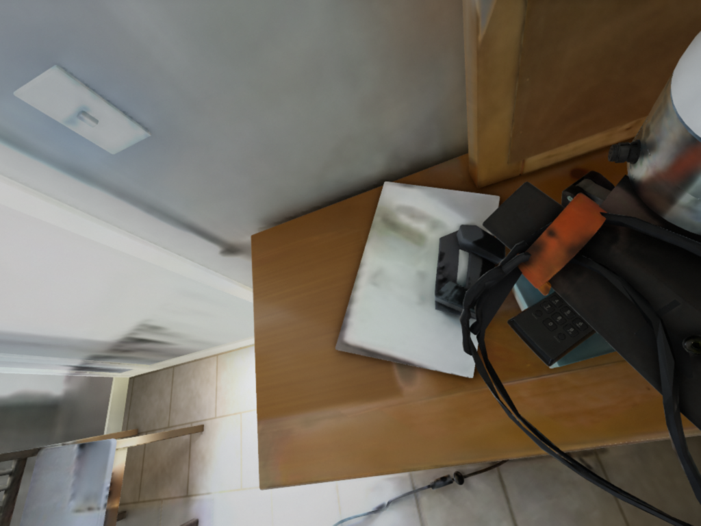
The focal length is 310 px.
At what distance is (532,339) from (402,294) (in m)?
0.242

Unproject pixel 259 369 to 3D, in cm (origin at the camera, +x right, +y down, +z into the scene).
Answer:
(-17.2, 20.0, 57.8)

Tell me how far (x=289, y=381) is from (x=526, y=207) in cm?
49.3

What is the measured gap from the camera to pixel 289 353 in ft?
1.862

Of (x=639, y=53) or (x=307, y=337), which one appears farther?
(x=307, y=337)

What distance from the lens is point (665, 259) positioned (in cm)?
13.9

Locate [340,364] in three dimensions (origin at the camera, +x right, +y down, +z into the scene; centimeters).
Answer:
(-1.7, 17.4, 52.5)

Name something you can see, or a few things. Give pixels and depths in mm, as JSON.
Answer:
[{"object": "chair", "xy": [81, 472], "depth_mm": 1138}]

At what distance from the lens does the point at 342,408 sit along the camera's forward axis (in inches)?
19.58

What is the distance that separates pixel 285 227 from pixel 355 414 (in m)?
0.403

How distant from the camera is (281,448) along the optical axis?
510 mm

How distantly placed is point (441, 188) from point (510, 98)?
19.0 cm

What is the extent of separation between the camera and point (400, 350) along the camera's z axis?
1.581 ft

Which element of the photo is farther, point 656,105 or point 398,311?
point 398,311

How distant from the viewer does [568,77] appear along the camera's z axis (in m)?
0.368

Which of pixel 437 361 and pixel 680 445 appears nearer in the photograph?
pixel 680 445

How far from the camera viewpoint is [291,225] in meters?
0.679

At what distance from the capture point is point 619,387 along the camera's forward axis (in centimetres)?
38.5
